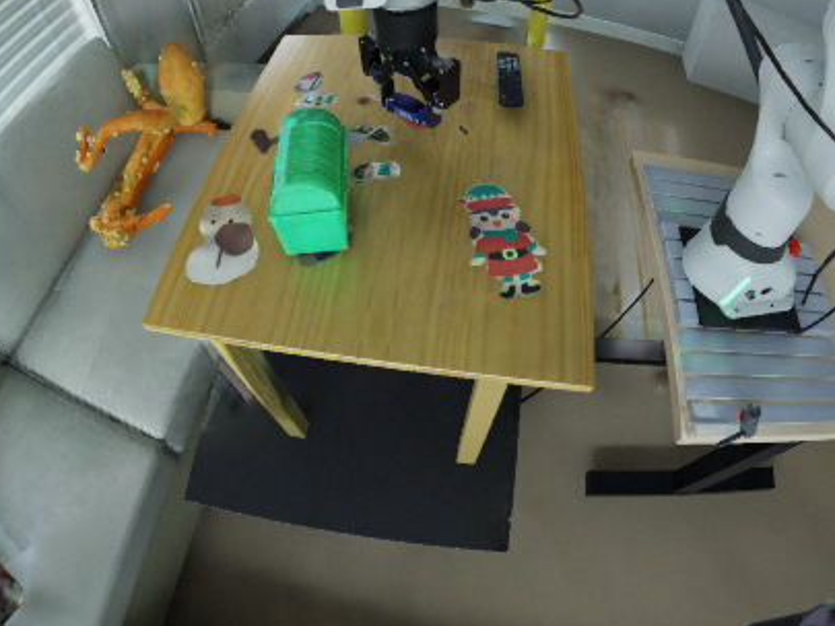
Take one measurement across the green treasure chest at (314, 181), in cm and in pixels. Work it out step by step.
Real size: about 8.0 cm
Edge pixels: (272, 180), (348, 182)
Size in the image = sqrt((348 - 272)^2 + (182 - 180)^2) = 76 px
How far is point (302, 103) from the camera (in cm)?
71.3
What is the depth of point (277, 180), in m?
0.50
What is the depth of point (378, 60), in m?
0.62
